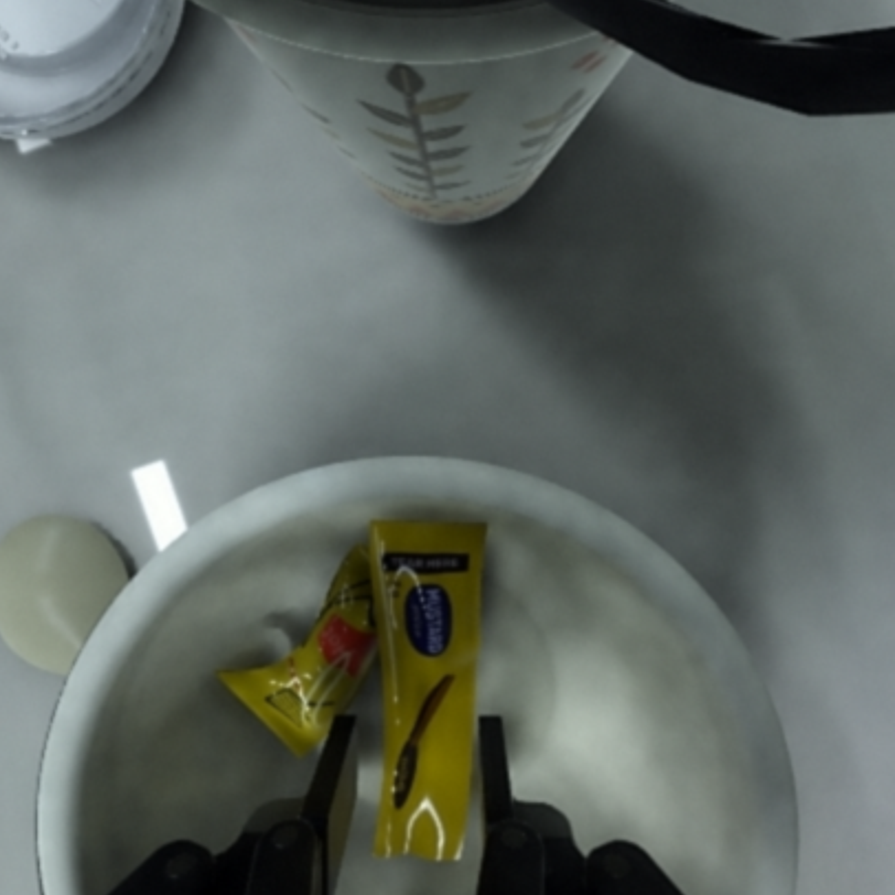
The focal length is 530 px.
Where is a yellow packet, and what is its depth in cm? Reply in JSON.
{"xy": [439, 616], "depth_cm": 13.9}
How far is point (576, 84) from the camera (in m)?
0.074
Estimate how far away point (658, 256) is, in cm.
15.7
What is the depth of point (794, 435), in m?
0.157
